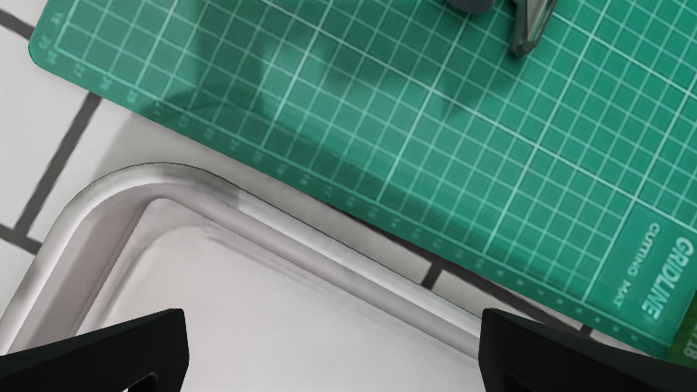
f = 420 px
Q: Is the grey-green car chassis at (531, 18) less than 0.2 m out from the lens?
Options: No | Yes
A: Yes
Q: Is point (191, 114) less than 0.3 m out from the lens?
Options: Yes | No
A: Yes
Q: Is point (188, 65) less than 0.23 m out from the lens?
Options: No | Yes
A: Yes
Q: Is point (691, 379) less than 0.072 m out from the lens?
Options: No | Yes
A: Yes
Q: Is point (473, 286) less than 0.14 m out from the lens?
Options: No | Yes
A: No
